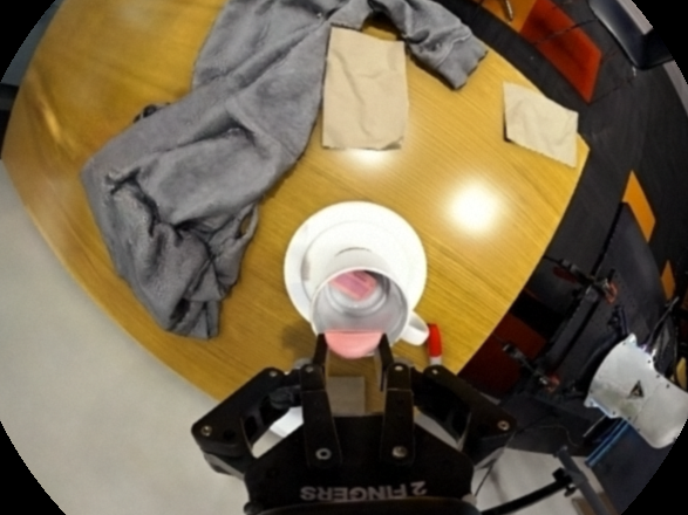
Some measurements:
* **the white mug at (395,318) distance to camera:** 0.249 m
* **the grey cloth garment at (209,146) distance from viewpoint:** 0.255 m
* **estimated 3D distance, the beige napkin at (546,129) to the white mug at (395,318):** 0.369 m
* **greater camera distance (the pink packet at (351,348), the point at (504,63)):** the point at (504,63)
* **the point at (580,364) or the beige napkin at (546,129) in front:** the beige napkin at (546,129)
* **closer one (the point at (529,204), the point at (344,27)):** the point at (344,27)
